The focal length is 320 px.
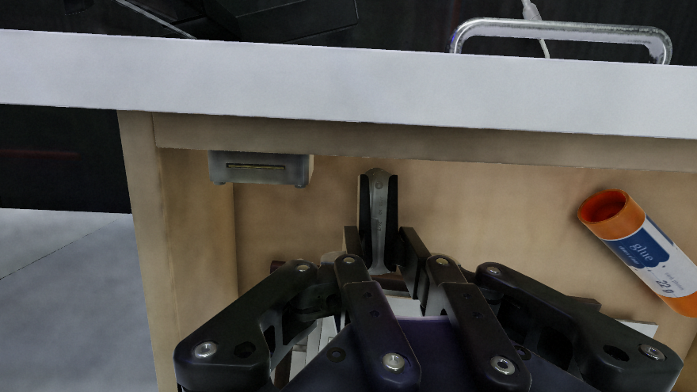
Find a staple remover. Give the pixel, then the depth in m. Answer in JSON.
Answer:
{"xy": [374, 221], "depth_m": 0.170}

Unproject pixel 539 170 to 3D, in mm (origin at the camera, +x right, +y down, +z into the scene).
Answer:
(119, -16, 203)

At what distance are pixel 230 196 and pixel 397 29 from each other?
0.785m

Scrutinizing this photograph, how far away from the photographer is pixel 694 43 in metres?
0.866

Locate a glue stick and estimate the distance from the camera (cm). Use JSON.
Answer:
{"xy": [615, 226], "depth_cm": 18.7}

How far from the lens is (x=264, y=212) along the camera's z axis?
20.4 cm

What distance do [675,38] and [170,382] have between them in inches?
49.77

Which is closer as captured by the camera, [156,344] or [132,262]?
[156,344]

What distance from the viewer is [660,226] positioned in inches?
8.53

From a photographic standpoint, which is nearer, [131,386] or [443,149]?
[443,149]

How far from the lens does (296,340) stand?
0.116m

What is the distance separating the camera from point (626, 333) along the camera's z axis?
93mm

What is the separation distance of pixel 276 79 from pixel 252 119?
0.027 m

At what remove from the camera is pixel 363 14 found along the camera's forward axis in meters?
0.814

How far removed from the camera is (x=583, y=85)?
89 mm

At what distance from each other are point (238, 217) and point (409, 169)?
4.51 inches

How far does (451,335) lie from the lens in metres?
0.092

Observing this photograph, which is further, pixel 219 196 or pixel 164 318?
pixel 219 196

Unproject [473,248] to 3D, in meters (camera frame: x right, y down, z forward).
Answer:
(0.083, 0.035, 0.216)
